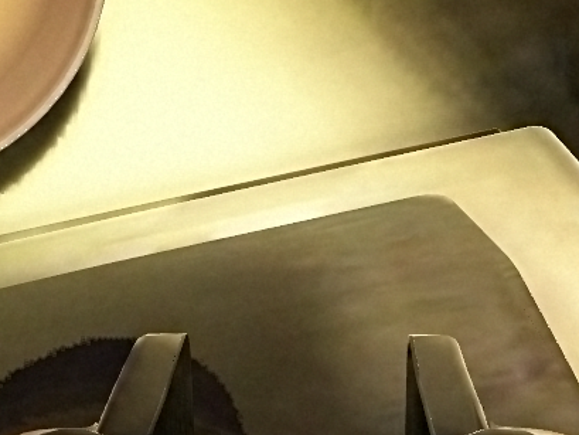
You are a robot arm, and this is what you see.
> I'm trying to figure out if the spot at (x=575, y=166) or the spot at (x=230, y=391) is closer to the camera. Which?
The spot at (x=230, y=391).
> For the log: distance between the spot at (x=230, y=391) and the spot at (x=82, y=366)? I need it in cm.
4.1 cm.
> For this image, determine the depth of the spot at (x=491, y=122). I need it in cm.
38.4 cm.
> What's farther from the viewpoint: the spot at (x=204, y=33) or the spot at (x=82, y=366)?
The spot at (x=204, y=33).
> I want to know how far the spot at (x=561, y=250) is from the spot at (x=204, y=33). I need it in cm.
14.1 cm.
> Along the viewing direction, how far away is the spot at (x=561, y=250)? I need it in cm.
27.5 cm.
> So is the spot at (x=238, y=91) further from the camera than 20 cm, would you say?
Yep.
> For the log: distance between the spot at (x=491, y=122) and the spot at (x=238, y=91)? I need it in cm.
8.3 cm.
